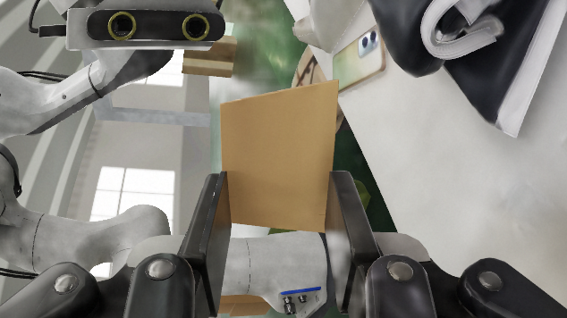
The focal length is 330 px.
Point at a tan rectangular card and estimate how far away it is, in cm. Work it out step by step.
Location: (279, 156)
Edges: (221, 148), (333, 156)
Apparent span = √((333 − 221)² + (156 − 148)²) = 112 px
Real span ≈ 3.2 cm
Depth = focal length × real span ÷ apparent span = 330 × 3.2 ÷ 112 = 9.4 cm
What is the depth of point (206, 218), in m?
0.073
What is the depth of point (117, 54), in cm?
31.8
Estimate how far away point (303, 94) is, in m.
0.085
